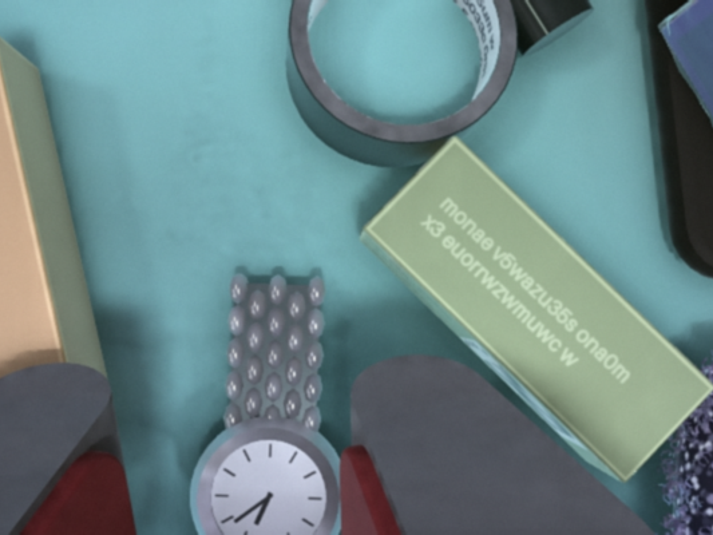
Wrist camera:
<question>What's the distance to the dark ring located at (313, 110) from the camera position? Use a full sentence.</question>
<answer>From the look of it, the dark ring located at (313, 110) is 14.6 cm from the camera.</answer>
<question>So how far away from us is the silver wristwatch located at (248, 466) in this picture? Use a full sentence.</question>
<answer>The silver wristwatch located at (248, 466) lies at roughly 14.5 cm from the camera.</answer>
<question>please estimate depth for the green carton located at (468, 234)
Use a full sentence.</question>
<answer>Along the camera's viewing axis, the green carton located at (468, 234) is 13.6 cm out.</answer>
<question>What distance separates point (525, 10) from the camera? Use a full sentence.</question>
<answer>In camera coordinates, point (525, 10) has a depth of 14.6 cm.</answer>
